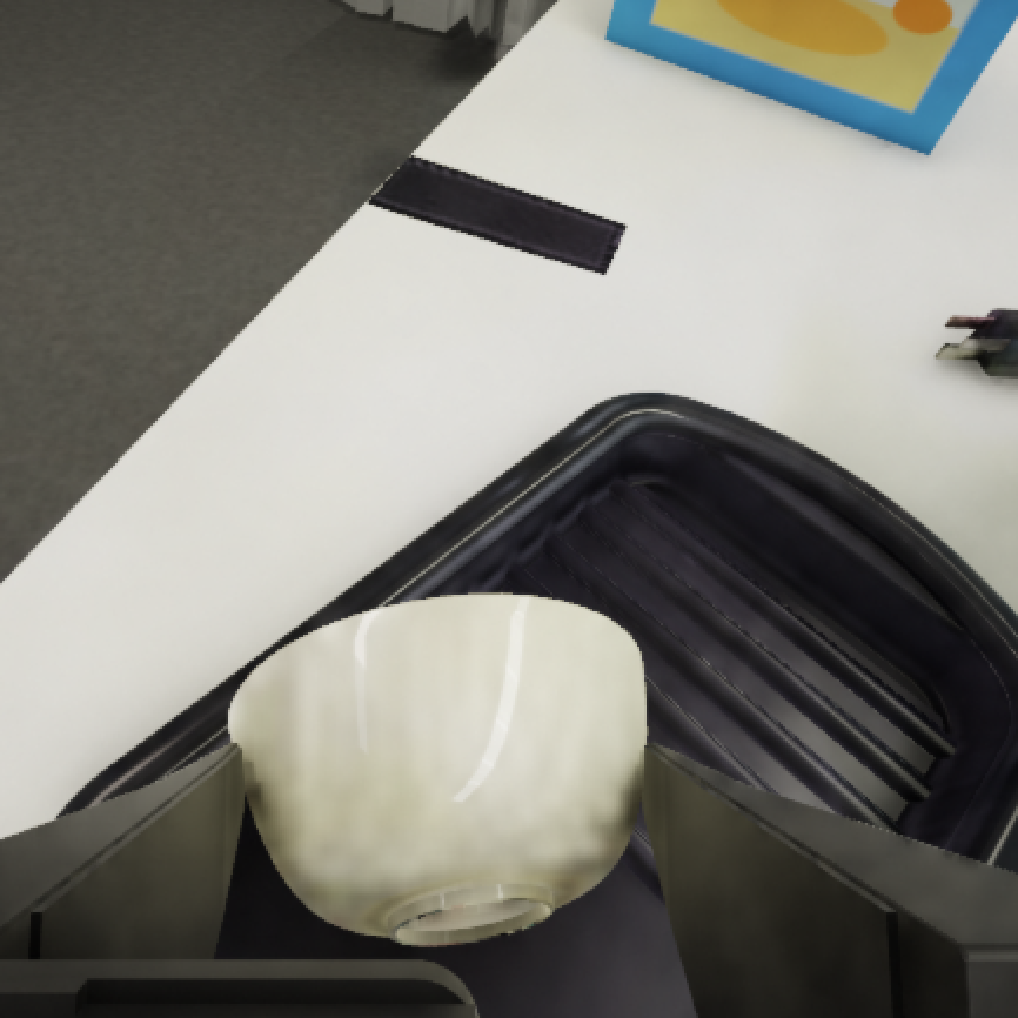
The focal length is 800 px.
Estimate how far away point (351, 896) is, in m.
0.124
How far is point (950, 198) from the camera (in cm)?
41.0
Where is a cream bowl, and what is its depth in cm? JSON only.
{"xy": [372, 786], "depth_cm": 11.8}
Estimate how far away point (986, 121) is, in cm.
46.8
